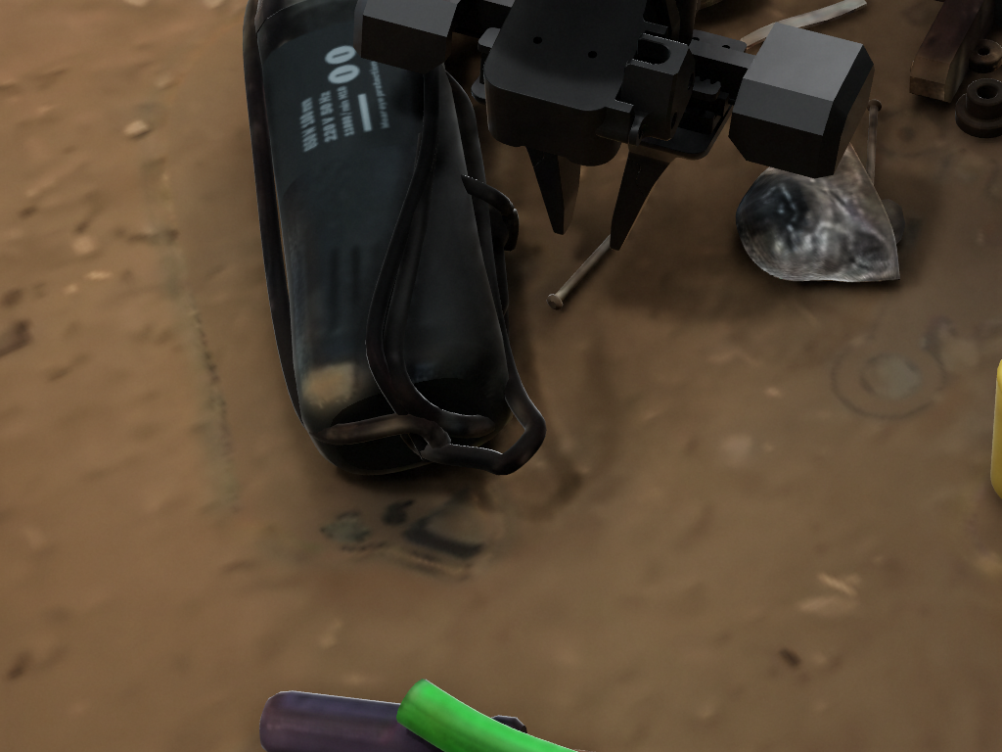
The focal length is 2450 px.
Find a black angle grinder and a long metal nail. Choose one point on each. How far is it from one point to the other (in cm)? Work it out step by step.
Black angle grinder: pixel (421, 217), depth ≈ 90.3 cm
Long metal nail: pixel (605, 247), depth ≈ 97.4 cm
Gap in the image plane ≈ 7.1 cm
Depth gap = 97.4 − 90.3 = 7.1 cm
Total distance = √(gap in the image plane² + depth gap²) = √(7.1² + 7.1²) = 10.0 cm
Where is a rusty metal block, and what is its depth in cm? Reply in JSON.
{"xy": [957, 27], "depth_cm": 100.9}
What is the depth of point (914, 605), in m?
0.85
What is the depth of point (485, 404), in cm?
88.2
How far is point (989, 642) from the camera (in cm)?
83.3
